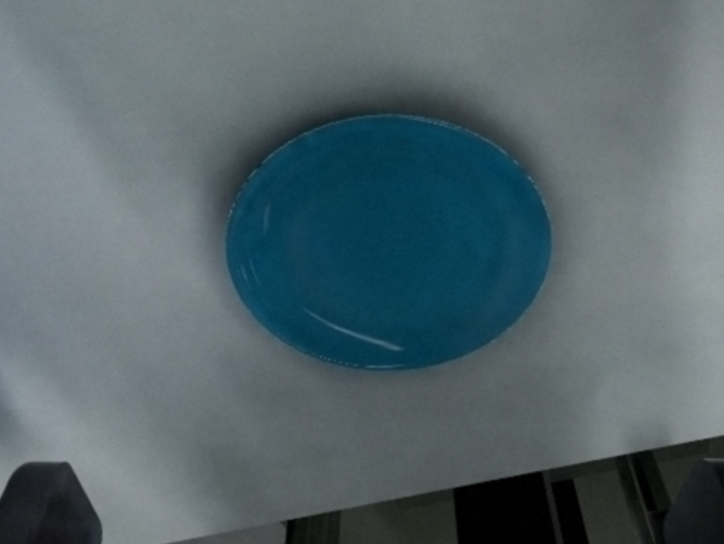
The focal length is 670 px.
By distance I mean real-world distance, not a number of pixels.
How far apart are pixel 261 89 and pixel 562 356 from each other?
14.5 cm

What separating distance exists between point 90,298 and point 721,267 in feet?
0.69

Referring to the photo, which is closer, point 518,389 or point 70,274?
point 70,274

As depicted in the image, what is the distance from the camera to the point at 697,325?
0.766ft

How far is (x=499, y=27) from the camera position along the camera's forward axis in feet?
0.55

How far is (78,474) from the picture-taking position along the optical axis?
0.981 ft

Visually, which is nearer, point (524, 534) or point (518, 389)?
point (518, 389)

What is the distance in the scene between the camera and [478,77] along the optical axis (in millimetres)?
175

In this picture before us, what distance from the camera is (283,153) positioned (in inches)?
7.04

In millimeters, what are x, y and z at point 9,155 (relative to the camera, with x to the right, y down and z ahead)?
(-100, -33, 193)

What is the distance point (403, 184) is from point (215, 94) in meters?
0.06

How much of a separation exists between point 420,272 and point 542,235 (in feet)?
0.13

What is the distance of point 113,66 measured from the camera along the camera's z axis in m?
0.17

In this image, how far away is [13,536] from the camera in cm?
8.0

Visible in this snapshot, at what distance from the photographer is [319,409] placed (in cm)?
26.7

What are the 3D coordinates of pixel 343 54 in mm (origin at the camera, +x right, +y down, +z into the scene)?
(-5, -55, 171)

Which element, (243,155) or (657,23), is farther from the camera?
(243,155)
